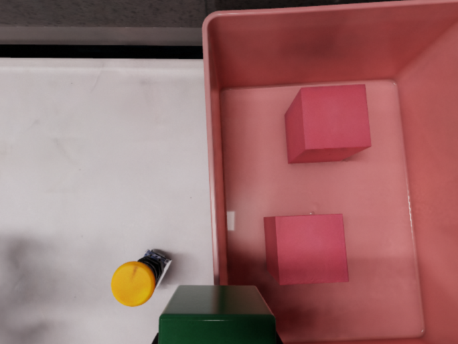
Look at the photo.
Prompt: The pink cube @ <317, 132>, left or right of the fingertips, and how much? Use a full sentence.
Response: I need to move sideways to line up with the pink cube @ <317, 132>, and the move is 9.2cm to the right.

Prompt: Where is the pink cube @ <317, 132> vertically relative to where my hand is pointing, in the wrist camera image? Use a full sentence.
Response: In the eye-in-hand camera, the up/down gap between the gripper's aim and the pink cube @ <317, 132> is 9.2cm up.

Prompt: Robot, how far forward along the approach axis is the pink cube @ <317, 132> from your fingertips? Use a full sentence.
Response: The pink cube @ <317, 132> lies ahead of the gripper tips, along the gripper axis, by 13.6cm.

